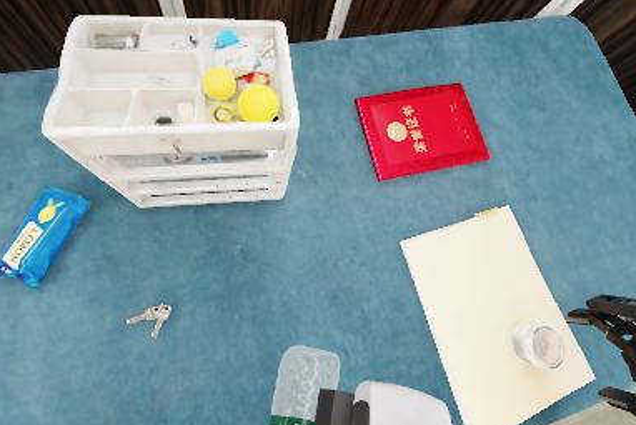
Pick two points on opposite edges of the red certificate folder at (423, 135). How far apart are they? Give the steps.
Real size ≈ 15.9 cm
Edges: (414, 88), (430, 171)
Size in the image = √((430 - 414)² + (171 - 88)²) = 85 px
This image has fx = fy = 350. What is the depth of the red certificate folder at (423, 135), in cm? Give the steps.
Distance from the camera = focal length · real size / size in the image = 350 · 15.9 / 85 = 65.5 cm
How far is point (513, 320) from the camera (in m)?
0.546
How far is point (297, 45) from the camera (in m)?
0.636
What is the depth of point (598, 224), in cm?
63.0
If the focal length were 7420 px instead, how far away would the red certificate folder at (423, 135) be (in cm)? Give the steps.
Distance from the camera = focal length · real size / size in the image = 7420 · 15.9 / 85 = 1388.0 cm
